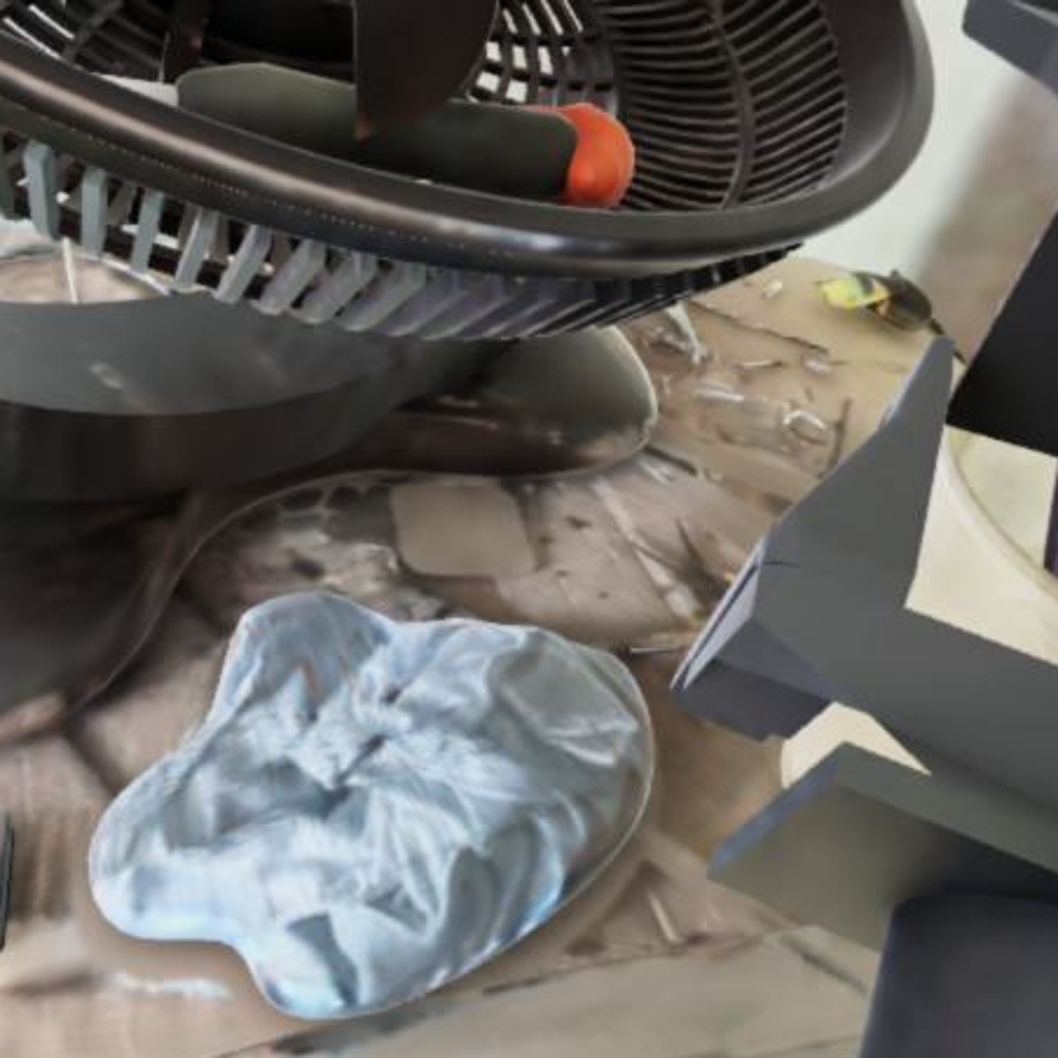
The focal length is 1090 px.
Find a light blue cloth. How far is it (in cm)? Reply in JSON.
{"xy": [342, 881], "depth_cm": 33.3}
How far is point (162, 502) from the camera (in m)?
0.43
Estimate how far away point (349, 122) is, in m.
0.31
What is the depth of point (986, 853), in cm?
13.5
